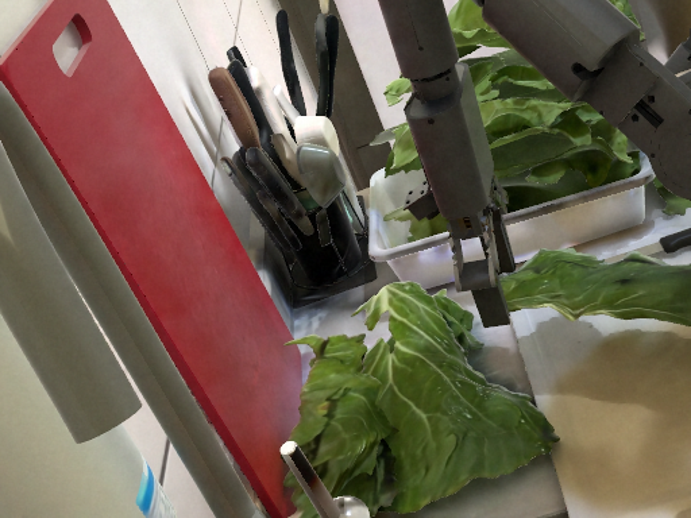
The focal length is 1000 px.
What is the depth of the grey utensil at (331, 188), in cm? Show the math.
Actual size ≈ 4.3 cm
Endpoints: (310, 195), (346, 184)
Size in pixels = √((346 - 310)² + (195 - 184)²) = 38 px
Distance = focal length · actual size / size in pixels = 1000 · 4.3 / 38 = 113.2 cm
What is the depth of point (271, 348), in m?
0.960
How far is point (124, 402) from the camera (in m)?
0.197
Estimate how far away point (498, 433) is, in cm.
80.6
